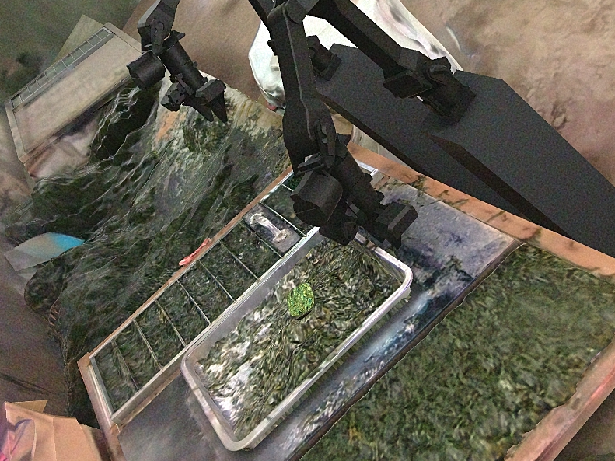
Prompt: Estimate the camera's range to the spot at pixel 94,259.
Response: 2.23 metres

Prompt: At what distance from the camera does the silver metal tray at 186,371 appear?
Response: 1.23 metres

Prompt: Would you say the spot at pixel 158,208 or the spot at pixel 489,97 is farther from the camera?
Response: the spot at pixel 158,208

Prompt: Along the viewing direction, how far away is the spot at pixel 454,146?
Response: 1.32 metres

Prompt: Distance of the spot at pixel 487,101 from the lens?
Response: 1.27 metres

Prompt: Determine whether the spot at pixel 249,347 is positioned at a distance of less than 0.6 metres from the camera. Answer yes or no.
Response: no

